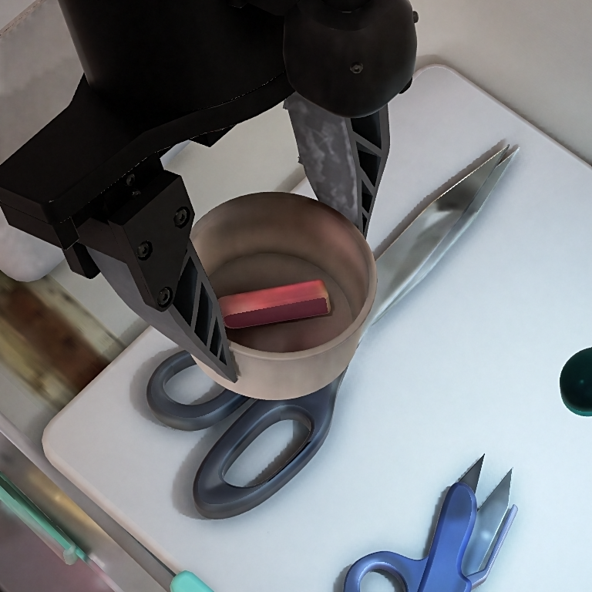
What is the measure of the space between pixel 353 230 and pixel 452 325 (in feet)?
0.898

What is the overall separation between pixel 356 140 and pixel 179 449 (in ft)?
0.947

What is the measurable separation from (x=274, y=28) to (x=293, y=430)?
1.177ft

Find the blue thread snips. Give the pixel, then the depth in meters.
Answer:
(456, 527), 0.715 meters

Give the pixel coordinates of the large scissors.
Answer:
[229, 499]

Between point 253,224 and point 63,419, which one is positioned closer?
point 253,224

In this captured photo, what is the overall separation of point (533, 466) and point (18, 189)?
0.390 metres

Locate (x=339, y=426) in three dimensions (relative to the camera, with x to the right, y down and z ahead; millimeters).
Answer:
(20, 60, 750)

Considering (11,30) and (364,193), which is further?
(11,30)

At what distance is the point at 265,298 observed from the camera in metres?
0.513

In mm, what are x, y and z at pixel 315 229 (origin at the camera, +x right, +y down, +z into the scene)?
(6, -21, 523)

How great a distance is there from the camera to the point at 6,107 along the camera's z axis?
0.642 m

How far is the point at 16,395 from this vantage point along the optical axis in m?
0.768

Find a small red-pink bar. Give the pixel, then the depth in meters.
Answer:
(289,304), 0.514 meters

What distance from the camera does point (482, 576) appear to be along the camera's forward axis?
27.86 inches

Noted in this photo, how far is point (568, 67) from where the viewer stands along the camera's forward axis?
863 millimetres

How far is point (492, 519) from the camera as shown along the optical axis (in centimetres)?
72.4

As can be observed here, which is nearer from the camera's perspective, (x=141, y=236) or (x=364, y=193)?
(x=141, y=236)

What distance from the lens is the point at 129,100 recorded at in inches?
16.64

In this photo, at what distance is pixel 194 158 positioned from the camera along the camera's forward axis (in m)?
0.832
